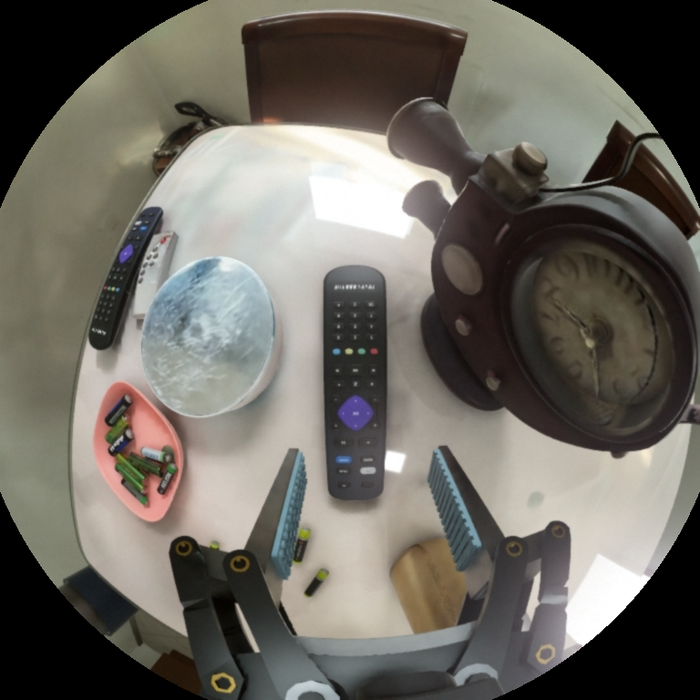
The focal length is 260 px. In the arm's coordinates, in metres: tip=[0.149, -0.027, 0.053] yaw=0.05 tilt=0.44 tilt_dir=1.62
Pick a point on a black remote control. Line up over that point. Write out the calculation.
Black remote control: pixel (364, 321)
Going straight down, the gripper lands at: (362, 438)
Error right in the image ≈ 0.002 m
Error up in the image ≈ 0.092 m
Image right, in the arm's axes = (cos(yaw), sin(yaw)) = (cos(0.05), sin(0.05)) = (0.999, 0.050)
Image up, in the arm's axes = (-sin(yaw), cos(yaw)) = (-0.050, 0.999)
Move = error right × image right + error up × image up = 0.002 × (0.999, 0.050) + 0.092 × (-0.050, 0.999) = (-0.003, 0.092) m
Goal = tip + move = (0.149, -0.027) + (-0.003, 0.092) = (0.146, 0.065) m
Length of the move = √((-0.003)² + 0.092²) = 0.092 m
Lined up before the move (within 0.02 m)? 0.092 ≥ 0.02, so no
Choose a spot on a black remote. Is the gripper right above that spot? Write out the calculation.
Black remote: pixel (146, 223)
Going straight down, the gripper lands at: (362, 438)
Error right in the image ≈ -0.272 m
Error up in the image ≈ 0.236 m
Image right, in the arm's axes = (cos(yaw), sin(yaw)) = (cos(0.05), sin(0.05)) = (0.999, 0.050)
Image up, in the arm's axes = (-sin(yaw), cos(yaw)) = (-0.050, 0.999)
Move = error right × image right + error up × image up = -0.272 × (0.999, 0.050) + 0.236 × (-0.050, 0.999) = (-0.284, 0.222) m
Goal = tip + move = (0.149, -0.027) + (-0.284, 0.222) = (-0.135, 0.195) m
Length of the move = √((-0.284)² + 0.222²) = 0.360 m
Lined up (within 0.02 m)? 0.360 ≥ 0.02, so no
